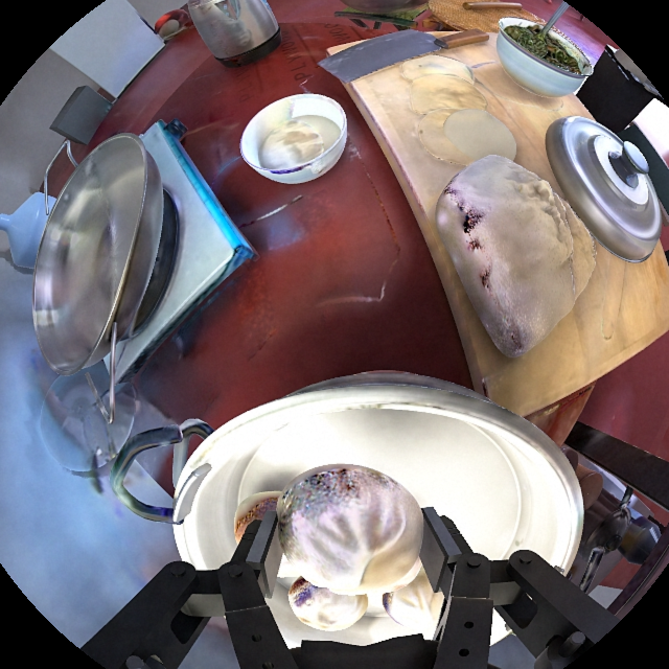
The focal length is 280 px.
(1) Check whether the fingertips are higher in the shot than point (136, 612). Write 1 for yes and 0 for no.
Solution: 1
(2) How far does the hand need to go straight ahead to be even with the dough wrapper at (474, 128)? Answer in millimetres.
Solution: 136 mm
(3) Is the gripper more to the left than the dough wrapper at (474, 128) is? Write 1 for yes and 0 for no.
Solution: 1
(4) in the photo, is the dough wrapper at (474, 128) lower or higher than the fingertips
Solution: higher
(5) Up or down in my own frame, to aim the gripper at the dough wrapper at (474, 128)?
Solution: up
